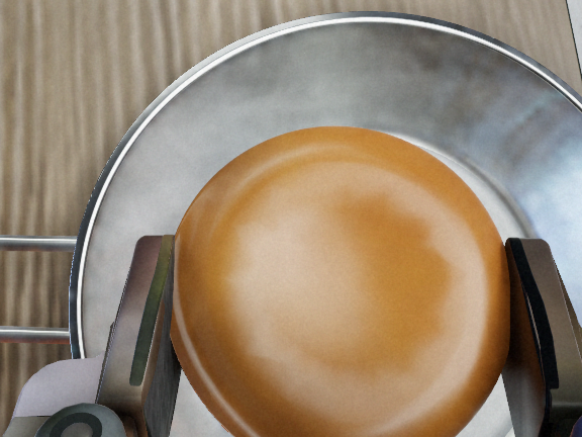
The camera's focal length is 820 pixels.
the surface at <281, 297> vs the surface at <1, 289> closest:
The surface at <281, 297>.
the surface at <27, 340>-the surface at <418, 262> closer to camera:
The surface at <418, 262>.
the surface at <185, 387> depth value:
0.19 m.
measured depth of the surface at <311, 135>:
0.15 m.
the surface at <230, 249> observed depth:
0.14 m.
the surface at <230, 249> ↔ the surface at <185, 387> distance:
0.06 m.
